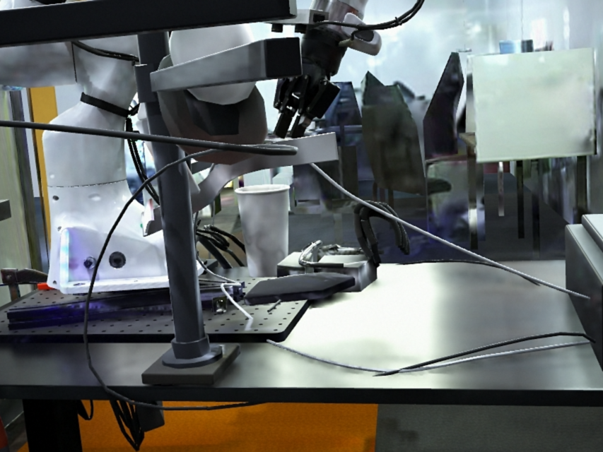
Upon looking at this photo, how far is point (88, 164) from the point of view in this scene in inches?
44.77

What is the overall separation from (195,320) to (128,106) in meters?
0.395

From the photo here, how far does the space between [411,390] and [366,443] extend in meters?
1.978

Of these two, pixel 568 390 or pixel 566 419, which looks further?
pixel 566 419

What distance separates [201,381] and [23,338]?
335mm

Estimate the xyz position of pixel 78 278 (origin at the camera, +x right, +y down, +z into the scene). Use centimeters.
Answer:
(-30.6, 7.2, 114.7)

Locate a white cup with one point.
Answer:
(268, 222)

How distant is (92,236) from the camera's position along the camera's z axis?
1137mm

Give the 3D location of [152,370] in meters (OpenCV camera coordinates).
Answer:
(-0.162, 0.157, 0.909)

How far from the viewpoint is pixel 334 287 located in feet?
3.934

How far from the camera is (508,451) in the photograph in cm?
262.3

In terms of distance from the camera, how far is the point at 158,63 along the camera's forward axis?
0.867 m

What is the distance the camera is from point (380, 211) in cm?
96.7

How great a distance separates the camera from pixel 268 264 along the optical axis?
1.374m

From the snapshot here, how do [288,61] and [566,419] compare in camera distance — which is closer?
[288,61]

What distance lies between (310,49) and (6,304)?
2.067 feet

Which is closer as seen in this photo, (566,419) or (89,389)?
(89,389)

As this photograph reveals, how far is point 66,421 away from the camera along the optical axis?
4.119 ft
